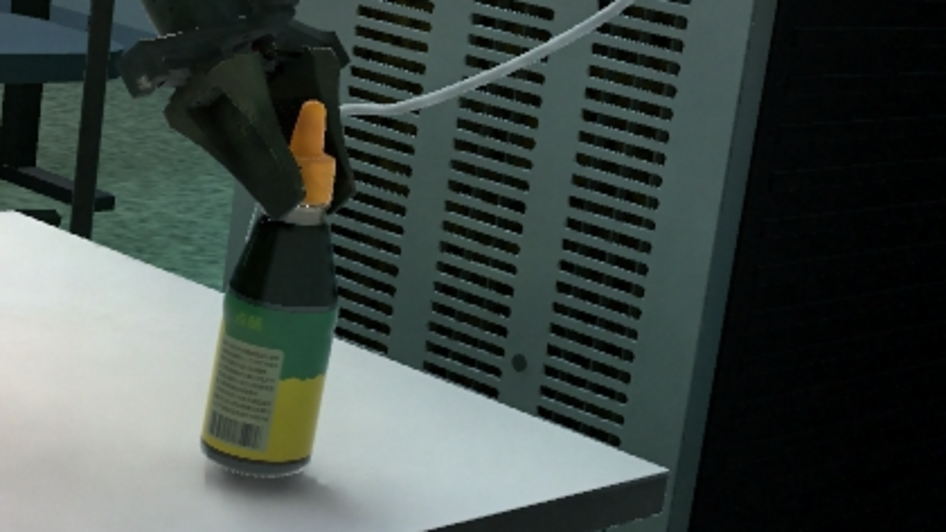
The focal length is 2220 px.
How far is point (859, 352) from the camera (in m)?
1.49
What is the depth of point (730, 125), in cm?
133.3
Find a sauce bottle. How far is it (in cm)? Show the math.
Position in the image: (251, 409)
Opposite edges: (218, 327), (330, 346)
Span in pixels = √((330 - 218)² + (346 - 327)²) = 114 px
Actual span ≈ 5.4 cm
Distance = focal length × actual span / span in pixels = 2220 × 5.4 / 114 = 105.2 cm
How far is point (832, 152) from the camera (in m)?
1.41
